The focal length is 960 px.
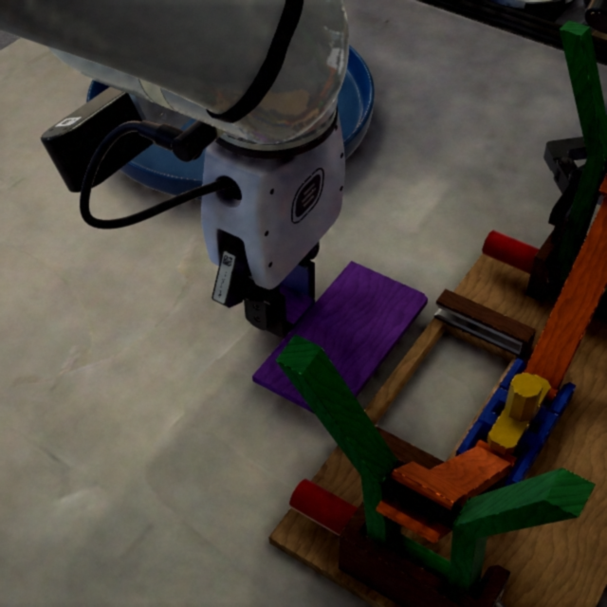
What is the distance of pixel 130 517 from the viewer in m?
0.59

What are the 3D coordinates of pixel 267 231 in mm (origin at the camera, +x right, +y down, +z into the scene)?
(-21, -42, 564)

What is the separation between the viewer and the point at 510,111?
0.86 m

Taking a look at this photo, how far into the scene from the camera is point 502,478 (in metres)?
0.60

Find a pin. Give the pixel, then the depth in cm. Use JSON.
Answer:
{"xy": [338, 512], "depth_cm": 54.8}

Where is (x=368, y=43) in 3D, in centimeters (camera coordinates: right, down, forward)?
(6.4, -25.5, 93.5)

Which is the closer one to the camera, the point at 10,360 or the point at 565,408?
the point at 565,408

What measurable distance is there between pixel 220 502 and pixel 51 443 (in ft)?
0.40

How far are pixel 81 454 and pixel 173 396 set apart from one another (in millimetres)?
72

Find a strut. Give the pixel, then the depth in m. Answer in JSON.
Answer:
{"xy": [440, 487], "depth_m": 0.453}

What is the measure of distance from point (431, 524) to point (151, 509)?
21.1 centimetres

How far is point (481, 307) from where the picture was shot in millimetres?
667

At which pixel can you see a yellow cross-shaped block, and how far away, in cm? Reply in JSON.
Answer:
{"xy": [524, 396], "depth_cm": 57.9}

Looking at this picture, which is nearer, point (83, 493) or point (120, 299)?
point (83, 493)

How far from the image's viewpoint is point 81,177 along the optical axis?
560mm

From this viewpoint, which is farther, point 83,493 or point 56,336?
point 56,336

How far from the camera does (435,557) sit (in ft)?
1.74

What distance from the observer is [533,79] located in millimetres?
891

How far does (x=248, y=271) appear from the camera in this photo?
637 mm

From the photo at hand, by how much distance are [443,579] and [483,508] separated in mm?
116
